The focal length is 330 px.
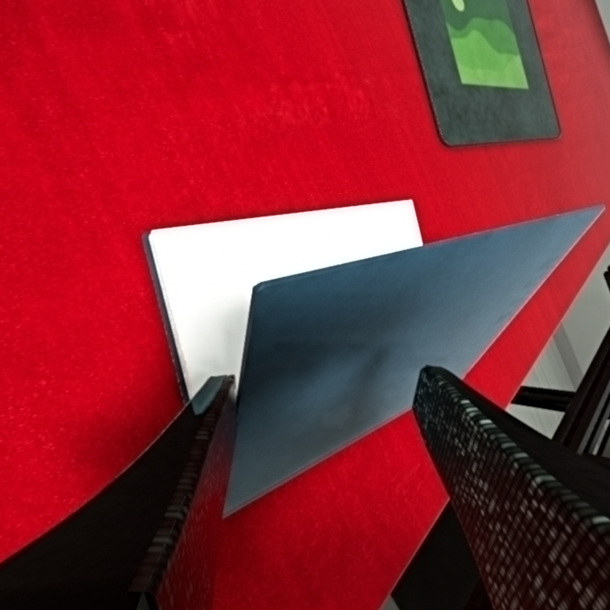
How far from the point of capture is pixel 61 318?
0.15 metres

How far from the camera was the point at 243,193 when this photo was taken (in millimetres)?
215

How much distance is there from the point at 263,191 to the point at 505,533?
206mm

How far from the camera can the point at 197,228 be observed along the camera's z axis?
7.07 inches

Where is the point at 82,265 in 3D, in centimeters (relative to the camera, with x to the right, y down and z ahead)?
(-11.5, -2.1, 16.2)

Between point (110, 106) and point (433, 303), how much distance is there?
0.20 meters

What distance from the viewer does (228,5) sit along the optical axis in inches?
8.63

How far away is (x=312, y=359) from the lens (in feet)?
0.37

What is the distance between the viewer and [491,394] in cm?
34.3

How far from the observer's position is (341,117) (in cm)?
26.7

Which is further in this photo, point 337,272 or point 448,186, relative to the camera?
point 448,186

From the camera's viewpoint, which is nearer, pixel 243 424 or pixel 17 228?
pixel 243 424

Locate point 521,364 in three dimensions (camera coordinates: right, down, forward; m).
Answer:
(0.228, 0.062, 0.378)

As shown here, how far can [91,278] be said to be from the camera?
0.16 m

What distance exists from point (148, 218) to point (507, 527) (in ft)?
0.64

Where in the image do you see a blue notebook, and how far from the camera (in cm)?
(297, 334), 9.7 cm

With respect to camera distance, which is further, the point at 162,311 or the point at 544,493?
the point at 162,311

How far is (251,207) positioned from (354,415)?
14.3cm
